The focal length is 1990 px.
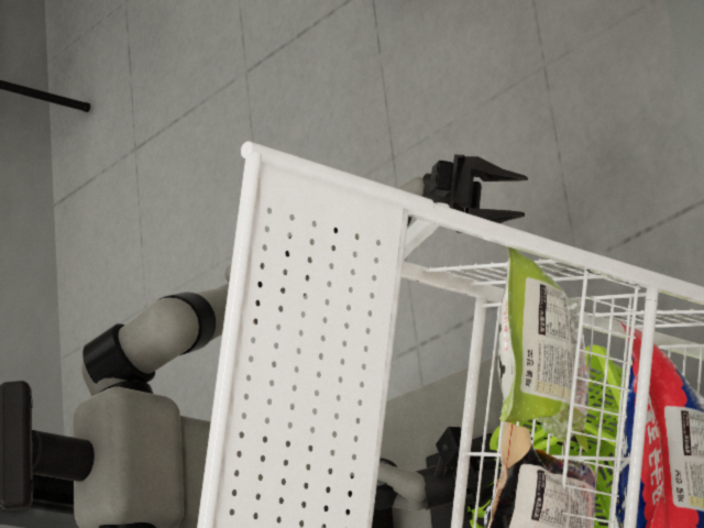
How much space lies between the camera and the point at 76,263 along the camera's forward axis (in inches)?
179.78

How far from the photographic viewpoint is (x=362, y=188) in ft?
5.77

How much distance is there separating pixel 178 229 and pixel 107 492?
1583 millimetres

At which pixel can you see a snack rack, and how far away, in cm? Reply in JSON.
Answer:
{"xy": [344, 198], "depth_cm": 174.9}

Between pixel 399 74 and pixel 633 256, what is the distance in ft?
2.47

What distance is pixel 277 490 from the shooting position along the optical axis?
1.68 meters

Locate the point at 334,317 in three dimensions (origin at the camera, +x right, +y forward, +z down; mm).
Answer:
(-15, 1734, 46)

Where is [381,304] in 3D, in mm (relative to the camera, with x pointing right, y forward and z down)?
(26, 1771, 36)

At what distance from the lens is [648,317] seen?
2014 mm

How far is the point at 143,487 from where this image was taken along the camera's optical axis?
9.098 ft

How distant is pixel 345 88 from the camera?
395.3 centimetres

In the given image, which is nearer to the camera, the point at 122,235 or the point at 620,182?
the point at 620,182

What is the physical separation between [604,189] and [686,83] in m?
0.23

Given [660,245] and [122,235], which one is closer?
[660,245]

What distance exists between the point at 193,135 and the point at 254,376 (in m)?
2.69

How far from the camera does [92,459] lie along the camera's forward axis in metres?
2.79

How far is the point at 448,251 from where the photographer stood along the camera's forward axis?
11.903 feet
